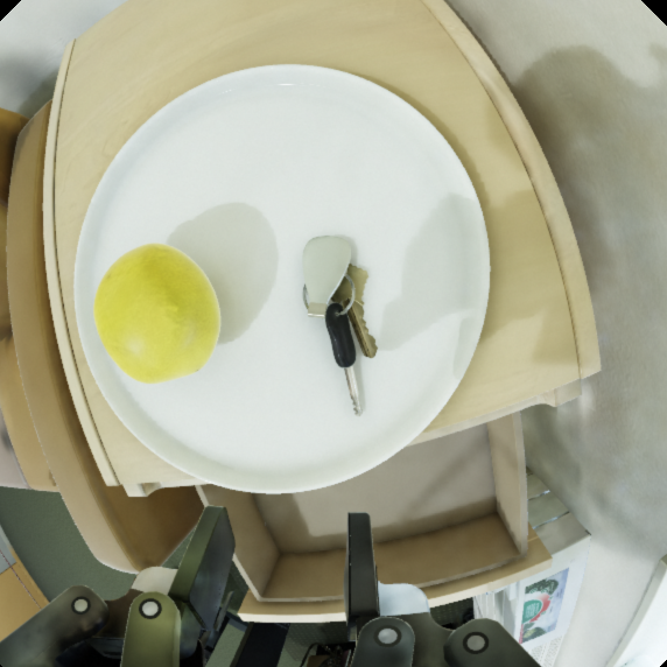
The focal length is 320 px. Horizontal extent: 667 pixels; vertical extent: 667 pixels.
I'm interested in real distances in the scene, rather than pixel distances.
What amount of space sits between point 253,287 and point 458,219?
11.8 centimetres

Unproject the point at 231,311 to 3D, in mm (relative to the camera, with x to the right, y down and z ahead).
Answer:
(-58, -12, 174)

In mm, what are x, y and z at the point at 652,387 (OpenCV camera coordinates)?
(287, 45, 180)

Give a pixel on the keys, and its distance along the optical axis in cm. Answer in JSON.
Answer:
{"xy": [317, 260], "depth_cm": 16.0}

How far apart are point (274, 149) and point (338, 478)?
0.627ft

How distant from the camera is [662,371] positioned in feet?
0.540

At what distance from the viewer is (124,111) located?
0.181 meters

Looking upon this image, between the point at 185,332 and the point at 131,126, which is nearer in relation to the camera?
the point at 185,332

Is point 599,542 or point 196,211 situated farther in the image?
point 599,542

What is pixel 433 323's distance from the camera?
16.3 centimetres

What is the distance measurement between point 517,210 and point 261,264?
153mm

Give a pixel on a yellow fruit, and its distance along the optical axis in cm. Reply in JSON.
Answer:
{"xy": [149, 339], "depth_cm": 12.1}

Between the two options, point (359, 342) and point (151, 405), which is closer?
point (359, 342)

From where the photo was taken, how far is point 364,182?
16.1 centimetres

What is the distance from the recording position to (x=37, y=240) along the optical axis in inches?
9.88

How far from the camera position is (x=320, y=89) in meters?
0.156

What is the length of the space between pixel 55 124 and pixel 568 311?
0.481 metres

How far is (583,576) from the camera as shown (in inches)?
11.11

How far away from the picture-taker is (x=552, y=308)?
0.160m
